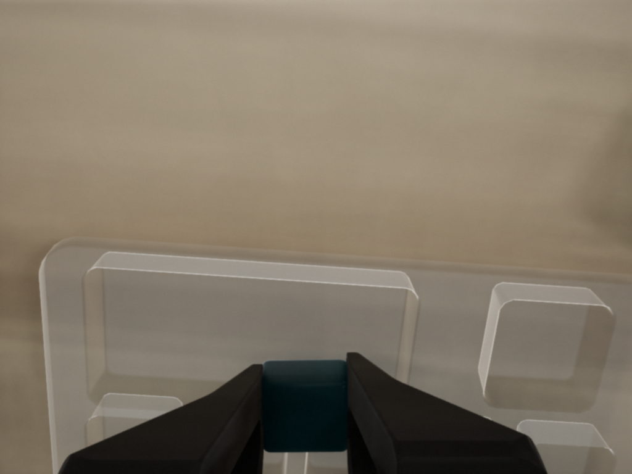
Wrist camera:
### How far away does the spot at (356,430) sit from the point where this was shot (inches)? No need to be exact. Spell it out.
Six inches.

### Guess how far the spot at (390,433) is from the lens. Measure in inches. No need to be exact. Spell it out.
Four inches.

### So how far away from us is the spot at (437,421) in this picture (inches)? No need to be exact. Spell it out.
Four inches.

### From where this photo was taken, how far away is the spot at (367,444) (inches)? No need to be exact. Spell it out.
Five inches.

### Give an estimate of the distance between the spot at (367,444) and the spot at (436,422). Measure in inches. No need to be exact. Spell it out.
One inch.

